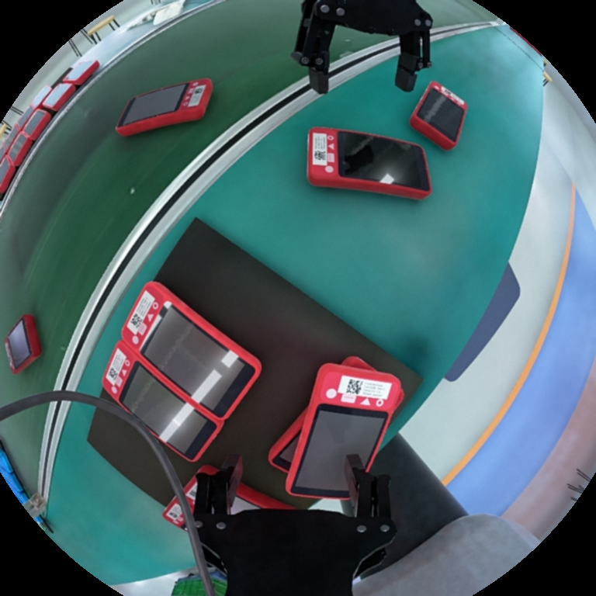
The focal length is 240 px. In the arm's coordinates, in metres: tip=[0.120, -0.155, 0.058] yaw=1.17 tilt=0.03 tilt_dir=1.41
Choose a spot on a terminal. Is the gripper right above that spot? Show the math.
Terminal: at (353, 425)
Going straight down, the gripper lands at: (292, 436)
Gap right in the image ≈ 0.044 m
Gap up in the image ≈ 0.020 m
Image right, in the arm's axes = (cos(yaw), sin(yaw)) = (cos(1.17), sin(1.17)) = (0.390, 0.921)
Image up, in the arm's axes = (-sin(yaw), cos(yaw)) = (-0.921, 0.390)
Move = gap right · image right + gap up · image up = 0.044 · (0.390, 0.921) + 0.020 · (-0.921, 0.390) = (-0.001, 0.048) m
Target = tip + move = (0.120, -0.155) + (-0.001, 0.048) = (0.119, -0.107) m
Length of the move = √((-0.001)² + 0.048²) = 0.048 m
Lined up (within 0.02 m)? 0.048 ≥ 0.02, so no
